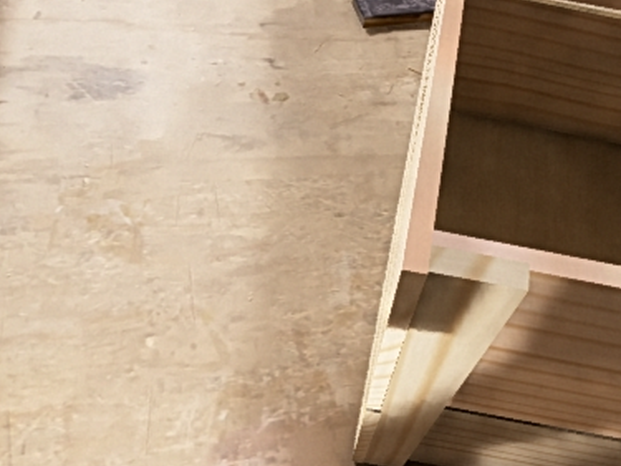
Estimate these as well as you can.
<question>Order the surface at column 592, row 156 and the narrow dark block at column 399, row 7 by distance to the camera: which is closest? Tell me briefly.</question>
<answer>Going with the surface at column 592, row 156.</answer>
<question>Depth-wise, which is further back, the surface at column 461, row 324 or the surface at column 447, row 14? Answer in a sentence.</question>
<answer>The farther one is the surface at column 447, row 14.</answer>
<question>The surface at column 206, row 57 and the surface at column 572, row 465: which of them is farther from the lens? Tell me briefly.</question>
<answer>The surface at column 206, row 57.</answer>
<question>How far does the camera sit from the surface at column 601, row 141? Tell me briefly.</question>
<answer>462 millimeters.</answer>
<question>what depth is the surface at column 482, row 70 at
Tell me briefly.</question>
<answer>About 448 millimeters from the camera.</answer>
<question>I want to know how far the narrow dark block at column 399, row 7 is from the surface at column 461, row 324. Answer in a sentence.</question>
<answer>It's about 514 millimeters.</answer>
